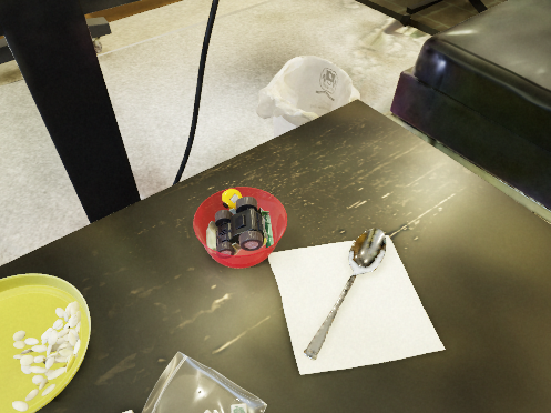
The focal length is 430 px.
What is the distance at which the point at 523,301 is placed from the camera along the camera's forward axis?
54.4cm

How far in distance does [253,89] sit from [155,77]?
383mm

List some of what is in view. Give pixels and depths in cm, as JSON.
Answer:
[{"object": "silver spoon", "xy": [368, 242], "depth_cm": 58.0}, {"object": "white paper", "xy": [391, 313], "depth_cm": 52.3}]

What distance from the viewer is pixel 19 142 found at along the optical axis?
1.348 meters

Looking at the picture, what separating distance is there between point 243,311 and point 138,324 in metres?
0.125

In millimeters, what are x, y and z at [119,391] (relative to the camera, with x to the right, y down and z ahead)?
(-166, 195, 450)

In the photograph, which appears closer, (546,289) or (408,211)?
(546,289)

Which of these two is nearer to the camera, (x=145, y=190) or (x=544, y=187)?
(x=544, y=187)

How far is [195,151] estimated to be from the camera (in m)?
1.351

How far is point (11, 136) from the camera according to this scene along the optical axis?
1.369 meters

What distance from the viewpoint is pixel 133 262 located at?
562 mm

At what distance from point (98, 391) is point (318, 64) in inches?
34.94

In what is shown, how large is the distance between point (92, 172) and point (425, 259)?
548mm

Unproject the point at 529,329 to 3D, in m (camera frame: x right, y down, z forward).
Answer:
(0.294, 0.143, 0.519)

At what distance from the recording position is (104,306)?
517mm

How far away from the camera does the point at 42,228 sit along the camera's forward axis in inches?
43.88

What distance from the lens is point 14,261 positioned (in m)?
0.557

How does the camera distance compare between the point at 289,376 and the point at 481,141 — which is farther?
the point at 481,141
